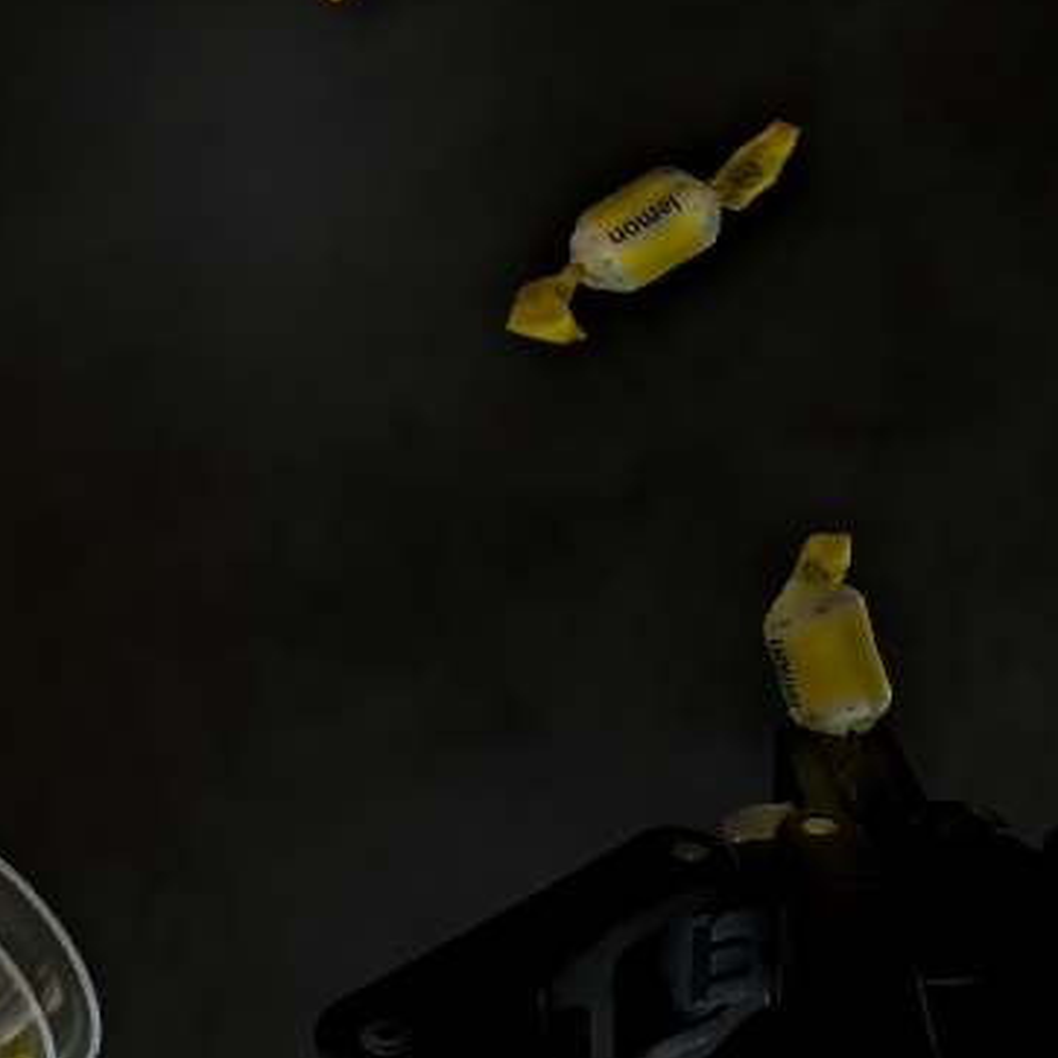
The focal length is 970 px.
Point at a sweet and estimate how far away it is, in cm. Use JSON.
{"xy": [813, 609], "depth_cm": 15.1}
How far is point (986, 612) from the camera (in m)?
0.189
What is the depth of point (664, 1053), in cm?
11.5
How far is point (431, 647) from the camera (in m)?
0.189
